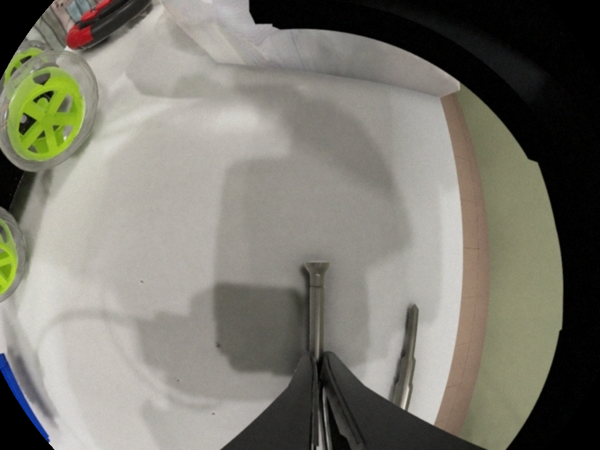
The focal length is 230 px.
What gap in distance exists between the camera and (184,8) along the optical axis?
67mm

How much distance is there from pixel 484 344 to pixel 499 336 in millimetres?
157

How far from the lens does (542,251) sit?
2.452 ft

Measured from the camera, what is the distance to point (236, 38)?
3.42 inches

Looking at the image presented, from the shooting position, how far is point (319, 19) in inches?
0.46

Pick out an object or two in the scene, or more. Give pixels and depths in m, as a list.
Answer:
- long metal rod (406, 382): 0.085 m

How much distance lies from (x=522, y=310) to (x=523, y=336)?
6.36 inches

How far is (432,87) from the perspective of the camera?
0.11m

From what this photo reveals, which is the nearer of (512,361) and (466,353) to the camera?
(512,361)

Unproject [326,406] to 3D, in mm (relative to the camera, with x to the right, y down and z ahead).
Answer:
(10, 71, 70)

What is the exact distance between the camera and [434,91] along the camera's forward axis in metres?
0.12

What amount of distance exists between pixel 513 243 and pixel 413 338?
5.077 feet

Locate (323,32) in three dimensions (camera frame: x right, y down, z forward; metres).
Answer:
(0.011, -0.094, 0.084)

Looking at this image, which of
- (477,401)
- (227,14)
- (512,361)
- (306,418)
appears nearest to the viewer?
(306,418)

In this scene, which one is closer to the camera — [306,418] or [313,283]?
[306,418]

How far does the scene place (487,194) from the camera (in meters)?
1.22

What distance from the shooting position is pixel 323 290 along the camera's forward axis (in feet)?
0.29
